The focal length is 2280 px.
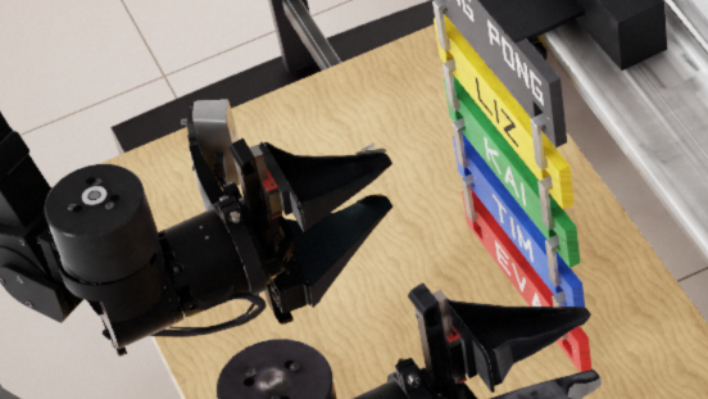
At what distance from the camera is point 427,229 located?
173.1 centimetres

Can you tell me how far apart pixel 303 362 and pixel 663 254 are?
1.358m

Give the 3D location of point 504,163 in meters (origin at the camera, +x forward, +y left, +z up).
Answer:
(1.464, -0.097, 0.023)

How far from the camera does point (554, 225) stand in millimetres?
1422

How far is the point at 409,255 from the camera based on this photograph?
1.716m

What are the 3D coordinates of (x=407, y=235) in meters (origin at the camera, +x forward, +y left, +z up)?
(1.730, -0.040, -0.027)

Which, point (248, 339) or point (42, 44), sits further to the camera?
point (42, 44)

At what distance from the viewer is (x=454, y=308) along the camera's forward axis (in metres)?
1.265

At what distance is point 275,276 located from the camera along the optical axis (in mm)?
1451

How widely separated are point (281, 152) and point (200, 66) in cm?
138.6

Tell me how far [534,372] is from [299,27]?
3.004 ft

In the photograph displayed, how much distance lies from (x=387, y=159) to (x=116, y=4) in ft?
4.929

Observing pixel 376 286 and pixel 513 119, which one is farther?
pixel 376 286

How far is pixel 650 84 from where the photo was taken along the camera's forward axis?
132.5 cm

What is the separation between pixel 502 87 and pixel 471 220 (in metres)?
0.186

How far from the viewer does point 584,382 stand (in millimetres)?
1303

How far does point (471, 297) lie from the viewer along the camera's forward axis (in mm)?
1681

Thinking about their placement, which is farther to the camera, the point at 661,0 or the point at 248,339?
the point at 248,339

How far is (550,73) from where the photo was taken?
4.316ft

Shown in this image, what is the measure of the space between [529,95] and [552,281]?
0.532ft

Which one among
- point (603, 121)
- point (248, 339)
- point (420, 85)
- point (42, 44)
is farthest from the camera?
point (42, 44)

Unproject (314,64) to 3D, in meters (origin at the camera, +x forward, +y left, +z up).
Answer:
(2.582, 0.044, 0.153)

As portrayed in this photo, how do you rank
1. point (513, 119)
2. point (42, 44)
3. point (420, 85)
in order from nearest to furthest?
point (513, 119)
point (420, 85)
point (42, 44)
